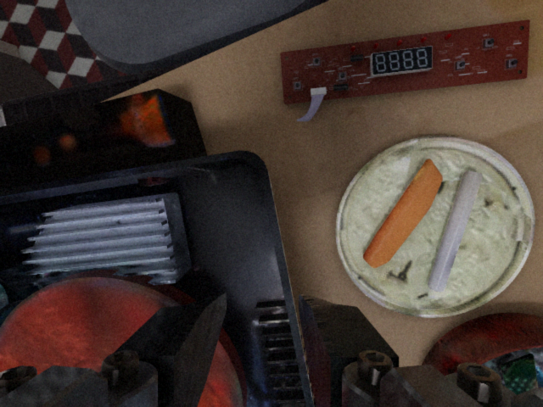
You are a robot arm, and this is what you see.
the pale grey cylinder located at 461,214 depth estimate ... 9.0 inches
distance from camera to the orange stick located at 401,213 ... 9.2 inches
sensor-to-point at 524,42 distance ... 8.4 inches
